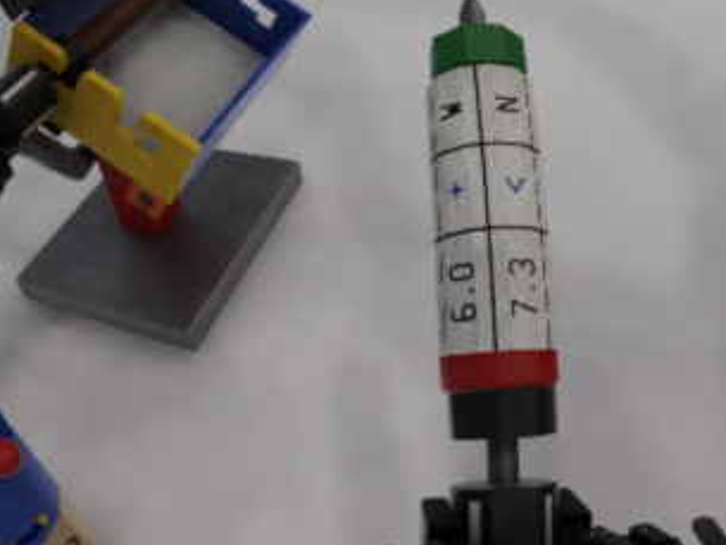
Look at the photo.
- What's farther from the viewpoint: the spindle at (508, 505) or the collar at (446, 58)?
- The collar
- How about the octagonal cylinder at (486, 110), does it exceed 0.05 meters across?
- No
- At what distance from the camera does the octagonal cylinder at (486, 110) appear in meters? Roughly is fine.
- 0.19 meters
